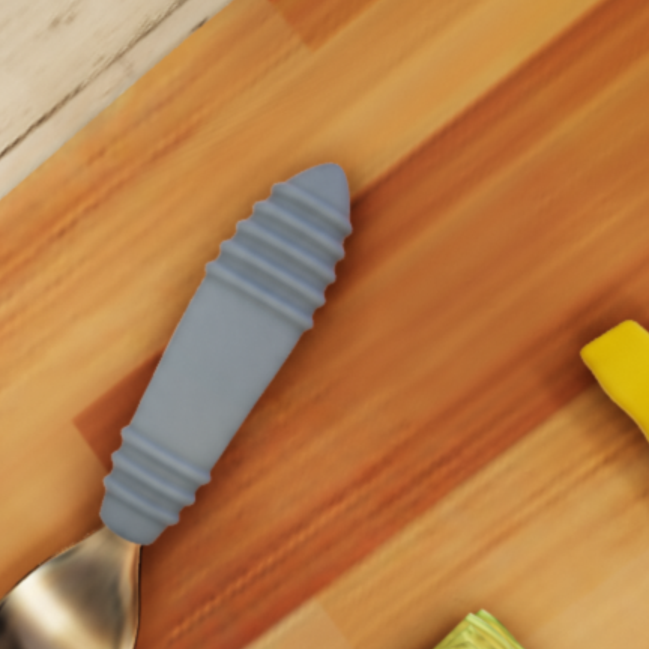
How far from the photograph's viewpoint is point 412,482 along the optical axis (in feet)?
0.720

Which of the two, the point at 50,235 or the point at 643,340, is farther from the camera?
the point at 50,235

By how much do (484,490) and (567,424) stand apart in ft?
0.066

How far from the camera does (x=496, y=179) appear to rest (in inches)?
8.92

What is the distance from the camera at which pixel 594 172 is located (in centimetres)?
22.4

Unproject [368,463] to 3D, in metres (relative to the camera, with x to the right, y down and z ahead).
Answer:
(0.009, 0.027, 0.221)

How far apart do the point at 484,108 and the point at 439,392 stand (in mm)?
57

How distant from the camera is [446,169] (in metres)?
0.228

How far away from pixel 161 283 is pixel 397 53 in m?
0.067

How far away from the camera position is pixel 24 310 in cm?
23.7

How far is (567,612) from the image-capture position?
21.2 cm

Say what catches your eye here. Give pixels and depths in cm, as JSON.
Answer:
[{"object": "spoon", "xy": [66, 613], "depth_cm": 22.3}]

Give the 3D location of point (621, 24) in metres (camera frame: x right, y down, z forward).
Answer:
(0.057, -0.058, 0.228)

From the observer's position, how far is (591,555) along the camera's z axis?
8.37 inches

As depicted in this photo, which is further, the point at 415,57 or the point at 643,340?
the point at 415,57

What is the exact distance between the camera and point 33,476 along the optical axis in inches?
9.09

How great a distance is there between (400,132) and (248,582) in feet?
0.311
